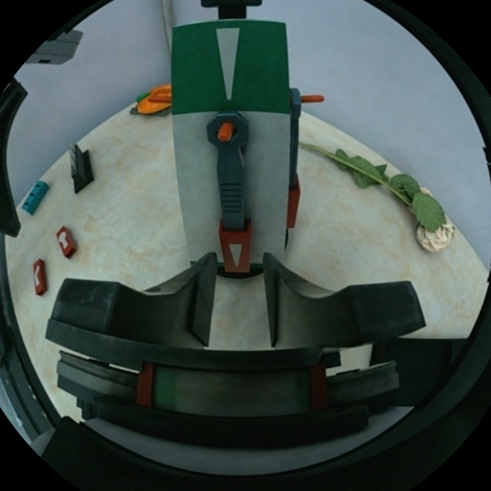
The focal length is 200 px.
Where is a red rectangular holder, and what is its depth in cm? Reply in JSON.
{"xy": [233, 246], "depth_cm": 13.8}
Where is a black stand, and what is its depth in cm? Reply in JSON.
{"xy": [79, 180], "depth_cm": 25.1}
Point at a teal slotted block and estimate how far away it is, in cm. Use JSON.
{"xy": [32, 206], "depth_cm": 24.5}
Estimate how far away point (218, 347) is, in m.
0.184
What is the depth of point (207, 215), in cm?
12.9
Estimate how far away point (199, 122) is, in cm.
7.4
